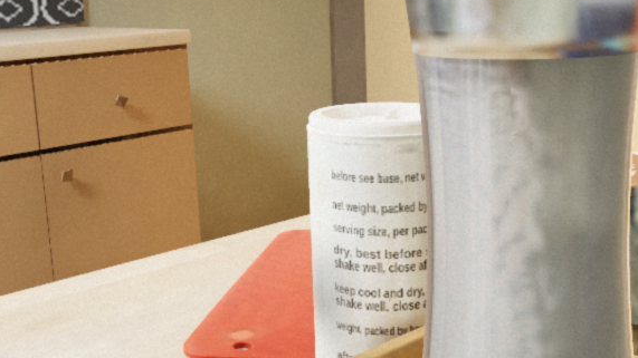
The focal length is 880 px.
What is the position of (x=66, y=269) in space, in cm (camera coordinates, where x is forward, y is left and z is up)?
(215.6, 61.4, -22.0)

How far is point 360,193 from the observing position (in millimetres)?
260

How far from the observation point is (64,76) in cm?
208.0

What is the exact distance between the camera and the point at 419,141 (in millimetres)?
256

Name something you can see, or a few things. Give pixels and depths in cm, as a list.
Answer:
- tall grinder [548, 255]: 16.3 cm

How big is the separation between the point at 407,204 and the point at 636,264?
66mm

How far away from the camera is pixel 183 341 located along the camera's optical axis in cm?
38.4

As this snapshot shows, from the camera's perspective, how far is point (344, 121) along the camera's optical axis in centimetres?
26.0

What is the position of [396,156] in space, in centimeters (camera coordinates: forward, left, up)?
(25.6, -2.3, 0.7)

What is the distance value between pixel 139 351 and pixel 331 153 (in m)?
0.16

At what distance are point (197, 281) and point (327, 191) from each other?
0.693ft

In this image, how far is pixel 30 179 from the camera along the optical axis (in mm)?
2060

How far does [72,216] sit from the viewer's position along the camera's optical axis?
214.6cm

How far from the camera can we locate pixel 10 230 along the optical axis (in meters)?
2.04
